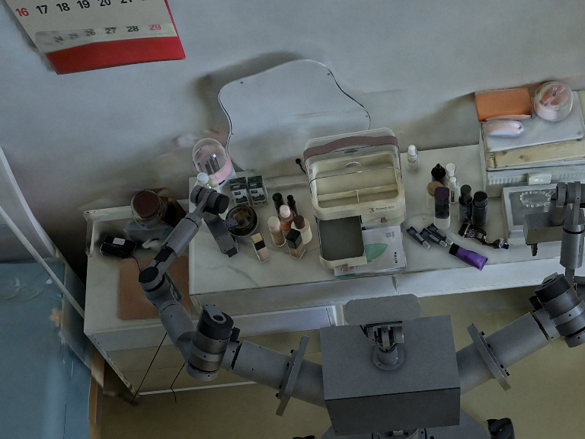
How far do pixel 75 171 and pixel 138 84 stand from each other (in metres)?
0.480

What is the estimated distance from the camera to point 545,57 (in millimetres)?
2671

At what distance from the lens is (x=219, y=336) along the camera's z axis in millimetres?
2205

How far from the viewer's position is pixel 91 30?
2.470 metres

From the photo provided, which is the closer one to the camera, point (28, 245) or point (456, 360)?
point (456, 360)

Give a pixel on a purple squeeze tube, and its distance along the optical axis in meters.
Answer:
[479,259], 2.790 meters

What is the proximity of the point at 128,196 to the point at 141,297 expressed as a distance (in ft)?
1.116

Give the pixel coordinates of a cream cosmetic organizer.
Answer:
[344,187]

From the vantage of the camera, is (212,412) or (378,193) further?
(212,412)

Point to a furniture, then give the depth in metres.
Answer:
(260,296), 2.904 metres

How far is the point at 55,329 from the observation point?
3.099 metres

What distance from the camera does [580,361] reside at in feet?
11.112

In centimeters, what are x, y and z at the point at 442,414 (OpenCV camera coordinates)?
(33.4, 43.4, 222.4)

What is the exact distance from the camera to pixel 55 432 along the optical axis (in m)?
2.969

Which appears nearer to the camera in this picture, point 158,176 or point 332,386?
point 332,386

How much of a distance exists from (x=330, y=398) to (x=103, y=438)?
1.603m

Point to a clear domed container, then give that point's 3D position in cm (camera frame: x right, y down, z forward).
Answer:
[210,152], at (-23.2, -19.1, 282.7)

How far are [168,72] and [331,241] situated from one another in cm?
65.5

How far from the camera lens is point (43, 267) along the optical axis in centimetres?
292.9

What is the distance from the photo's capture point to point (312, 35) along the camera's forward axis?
2.552 meters

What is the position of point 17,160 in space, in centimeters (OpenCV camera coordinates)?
(-82.2, -17.6, 298.0)
